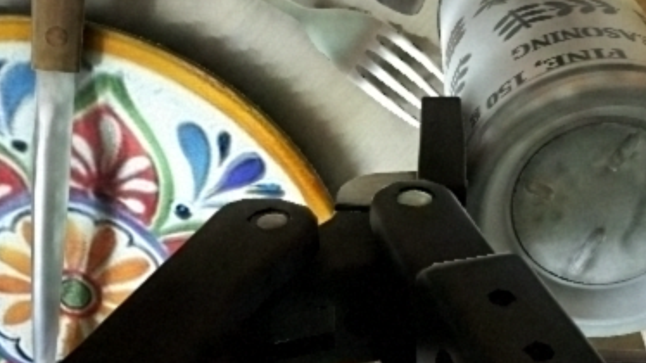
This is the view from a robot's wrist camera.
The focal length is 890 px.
**Question:** pointing line of jaws within 0.03 m of the fork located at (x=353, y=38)
**Answer:** no

**Question:** How far off is the fork from whoever took this picture?
**Answer:** ~0.362 m

